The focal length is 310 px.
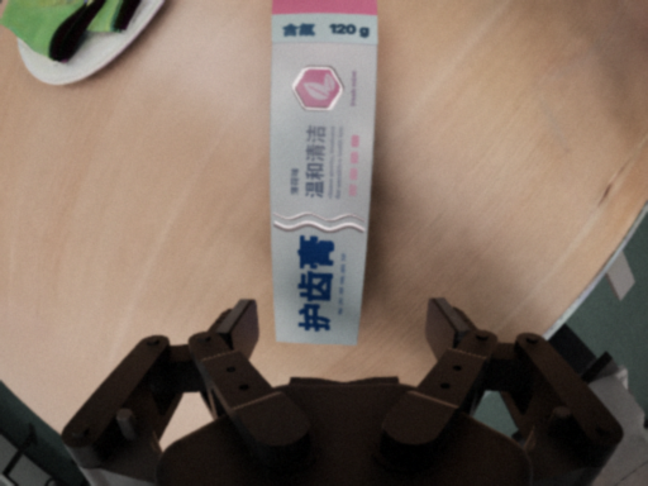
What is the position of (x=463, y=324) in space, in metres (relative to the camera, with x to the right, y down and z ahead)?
(0.053, 0.031, 0.110)

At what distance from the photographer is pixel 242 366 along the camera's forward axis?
7.8cm

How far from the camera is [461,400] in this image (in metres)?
0.061

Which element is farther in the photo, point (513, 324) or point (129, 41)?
point (513, 324)

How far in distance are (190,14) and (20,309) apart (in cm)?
41.2

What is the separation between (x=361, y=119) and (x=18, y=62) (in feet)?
1.136

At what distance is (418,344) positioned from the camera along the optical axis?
0.258m

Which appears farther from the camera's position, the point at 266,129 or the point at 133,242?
the point at 133,242

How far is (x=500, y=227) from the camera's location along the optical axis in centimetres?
21.8

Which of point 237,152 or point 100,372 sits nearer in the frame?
point 237,152

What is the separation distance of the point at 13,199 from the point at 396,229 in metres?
0.392

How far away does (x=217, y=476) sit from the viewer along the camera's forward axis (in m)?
0.048

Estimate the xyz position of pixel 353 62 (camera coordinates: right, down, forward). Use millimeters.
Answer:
(16, -95, 146)

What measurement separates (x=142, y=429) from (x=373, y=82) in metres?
0.176

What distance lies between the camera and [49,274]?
0.250m

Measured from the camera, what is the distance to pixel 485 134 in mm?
194

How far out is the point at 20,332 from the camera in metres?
0.291
